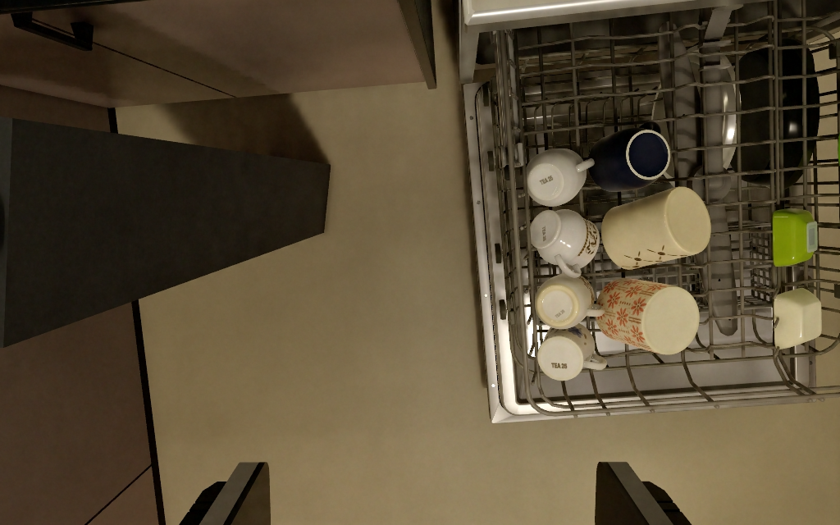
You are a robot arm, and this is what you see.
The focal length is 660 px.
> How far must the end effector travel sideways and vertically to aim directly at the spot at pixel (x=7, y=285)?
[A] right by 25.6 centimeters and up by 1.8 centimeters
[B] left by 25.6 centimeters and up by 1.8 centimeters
[B] left by 25.6 centimeters and up by 1.8 centimeters
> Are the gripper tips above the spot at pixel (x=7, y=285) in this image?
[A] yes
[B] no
[B] no
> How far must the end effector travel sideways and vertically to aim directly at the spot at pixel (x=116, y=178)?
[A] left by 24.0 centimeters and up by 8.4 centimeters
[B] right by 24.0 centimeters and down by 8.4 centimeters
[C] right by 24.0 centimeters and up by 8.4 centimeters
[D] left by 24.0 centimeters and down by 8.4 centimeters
[A] left by 24.0 centimeters and up by 8.4 centimeters
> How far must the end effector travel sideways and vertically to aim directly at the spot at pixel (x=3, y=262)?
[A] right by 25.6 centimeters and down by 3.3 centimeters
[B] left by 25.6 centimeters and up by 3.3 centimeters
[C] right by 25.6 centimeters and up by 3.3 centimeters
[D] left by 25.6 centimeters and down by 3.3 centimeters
[B] left by 25.6 centimeters and up by 3.3 centimeters
